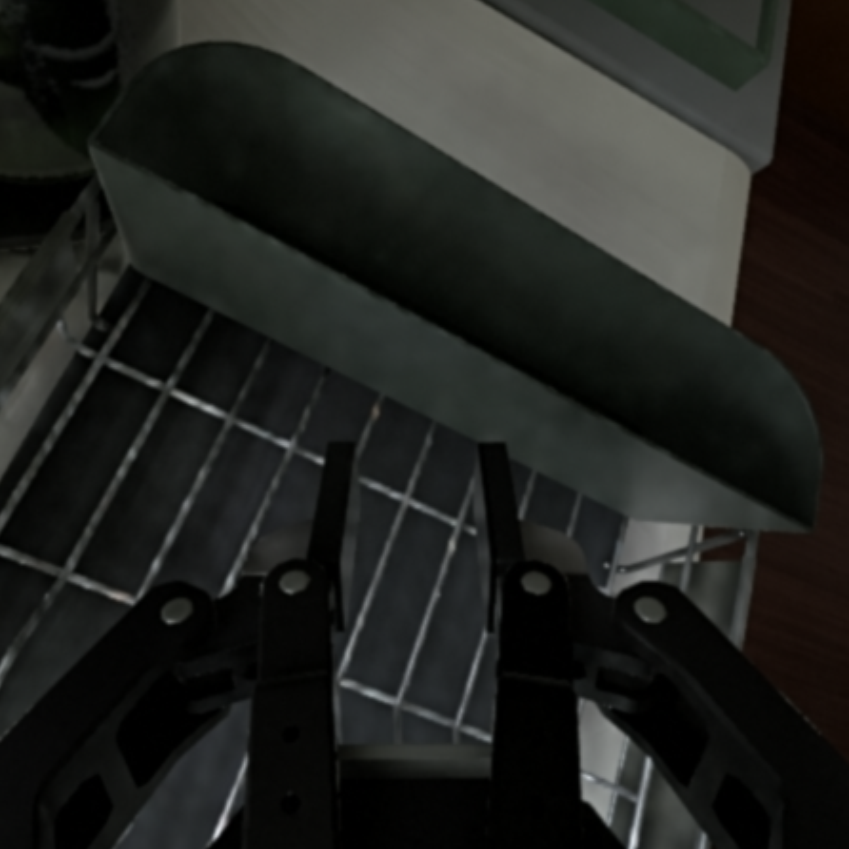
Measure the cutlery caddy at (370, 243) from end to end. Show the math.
Physical size ≈ 32.0 cm
Endpoints: (108, 112), (822, 469)
Size in the image = √((822 - 108)² + (469 - 112)²) = 798 px
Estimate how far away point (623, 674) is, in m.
0.119
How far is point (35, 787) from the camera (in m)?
0.091
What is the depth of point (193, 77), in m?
0.243
